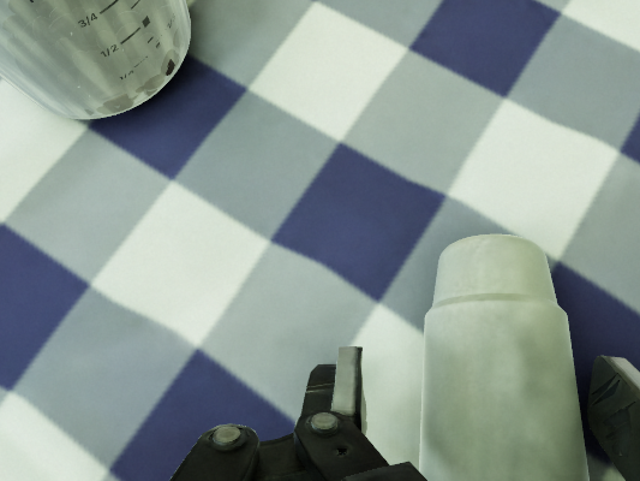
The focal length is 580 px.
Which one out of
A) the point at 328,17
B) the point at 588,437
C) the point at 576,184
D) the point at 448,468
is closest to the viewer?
the point at 448,468

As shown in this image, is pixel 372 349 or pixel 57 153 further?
pixel 57 153

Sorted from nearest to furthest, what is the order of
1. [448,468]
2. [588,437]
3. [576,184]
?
[448,468]
[588,437]
[576,184]

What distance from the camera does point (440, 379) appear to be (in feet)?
0.475

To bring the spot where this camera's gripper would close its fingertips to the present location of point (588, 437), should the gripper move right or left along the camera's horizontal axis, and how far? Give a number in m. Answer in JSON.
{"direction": "right", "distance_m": 0.035}

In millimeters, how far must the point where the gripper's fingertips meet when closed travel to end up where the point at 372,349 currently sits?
31

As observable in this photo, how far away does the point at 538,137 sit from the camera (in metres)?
0.196

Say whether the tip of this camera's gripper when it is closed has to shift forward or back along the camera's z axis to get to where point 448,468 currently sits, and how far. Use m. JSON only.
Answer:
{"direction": "back", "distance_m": 0.029}

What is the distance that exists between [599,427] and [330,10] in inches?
6.56

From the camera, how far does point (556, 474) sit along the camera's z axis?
5.04 inches

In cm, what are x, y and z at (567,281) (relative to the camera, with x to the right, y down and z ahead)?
(7.8, 1.3, 18.1)

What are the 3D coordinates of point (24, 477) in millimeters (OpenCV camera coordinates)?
(-88, 71, 175)

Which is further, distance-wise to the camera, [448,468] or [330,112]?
[330,112]

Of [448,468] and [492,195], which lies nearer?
[448,468]

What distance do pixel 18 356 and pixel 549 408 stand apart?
15.9 centimetres

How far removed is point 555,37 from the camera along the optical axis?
0.680ft

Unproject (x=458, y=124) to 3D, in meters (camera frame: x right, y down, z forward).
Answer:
(0.048, -0.040, 0.200)

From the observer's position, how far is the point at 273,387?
177 millimetres

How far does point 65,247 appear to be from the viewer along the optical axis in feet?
0.643

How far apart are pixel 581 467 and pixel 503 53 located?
141mm

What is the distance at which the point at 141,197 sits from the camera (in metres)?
0.199

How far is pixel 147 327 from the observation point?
18.6 cm

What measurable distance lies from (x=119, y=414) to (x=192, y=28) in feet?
0.460

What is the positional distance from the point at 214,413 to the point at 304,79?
118mm

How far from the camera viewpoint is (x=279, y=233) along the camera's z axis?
19.2 cm

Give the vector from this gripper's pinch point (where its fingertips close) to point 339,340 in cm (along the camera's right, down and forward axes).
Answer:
(-3.7, -0.6, 1.7)

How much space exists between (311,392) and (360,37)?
0.135 m
